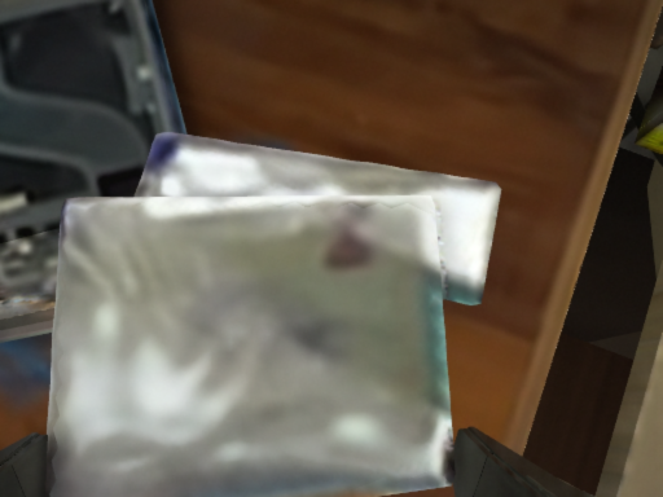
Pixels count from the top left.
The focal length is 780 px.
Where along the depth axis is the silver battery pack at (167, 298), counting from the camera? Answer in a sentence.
In camera coordinates, the silver battery pack at (167, 298) has a depth of 14.6 cm.
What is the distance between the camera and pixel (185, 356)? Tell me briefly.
Pixel (185, 356) is at a depth of 14.4 cm.
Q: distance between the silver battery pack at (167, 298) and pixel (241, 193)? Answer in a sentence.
The vector from the silver battery pack at (167, 298) to pixel (241, 193) has a length of 2.7 cm.
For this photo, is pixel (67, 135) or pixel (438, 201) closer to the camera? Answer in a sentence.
Measured from the camera, the closer of pixel (67, 135) and pixel (438, 201) is pixel (438, 201).
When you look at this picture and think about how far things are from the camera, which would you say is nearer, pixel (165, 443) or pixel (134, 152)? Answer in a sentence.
In this photo, of pixel (165, 443) and pixel (134, 152), the one closer to the camera is pixel (165, 443).
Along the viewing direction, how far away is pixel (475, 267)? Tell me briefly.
The picture puts pixel (475, 267) at a depth of 15.7 cm.
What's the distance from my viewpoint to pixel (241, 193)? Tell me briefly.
Pixel (241, 193) has a depth from the camera of 15.8 cm.
